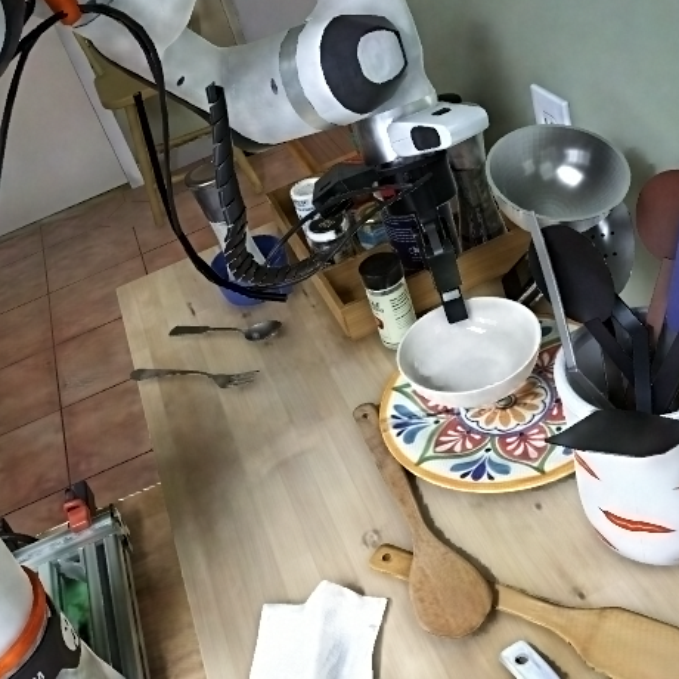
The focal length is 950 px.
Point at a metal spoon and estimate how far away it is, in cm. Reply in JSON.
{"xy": [260, 332], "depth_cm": 123.2}
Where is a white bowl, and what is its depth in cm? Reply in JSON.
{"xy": [511, 340], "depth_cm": 97.1}
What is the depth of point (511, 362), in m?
0.957
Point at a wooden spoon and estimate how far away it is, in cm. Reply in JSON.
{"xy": [458, 592], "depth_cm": 82.2}
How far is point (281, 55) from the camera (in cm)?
82.6
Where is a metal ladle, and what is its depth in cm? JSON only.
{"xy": [579, 164], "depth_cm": 80.3}
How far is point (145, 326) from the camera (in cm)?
132.7
